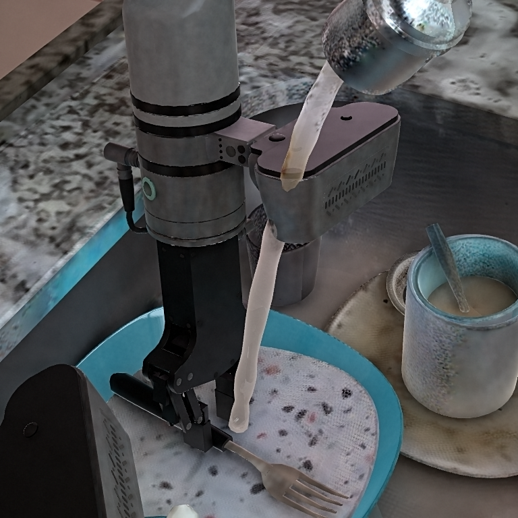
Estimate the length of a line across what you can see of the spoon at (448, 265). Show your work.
Physical size ~ 6.1 cm
Opposite edges: (432, 224), (467, 312)
Apparent size = sqrt((467 - 432)**2 + (312 - 224)**2) = 95 px
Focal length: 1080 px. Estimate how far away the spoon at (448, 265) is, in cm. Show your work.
Distance = focal length * physical size / apparent size = 1080 * 6.1 / 95 = 69.3 cm
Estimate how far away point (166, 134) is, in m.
0.549
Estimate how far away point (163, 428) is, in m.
0.698
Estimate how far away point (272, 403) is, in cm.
70.5
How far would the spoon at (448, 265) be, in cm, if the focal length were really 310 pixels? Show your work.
Distance = focal length * physical size / apparent size = 310 * 6.1 / 95 = 19.9 cm
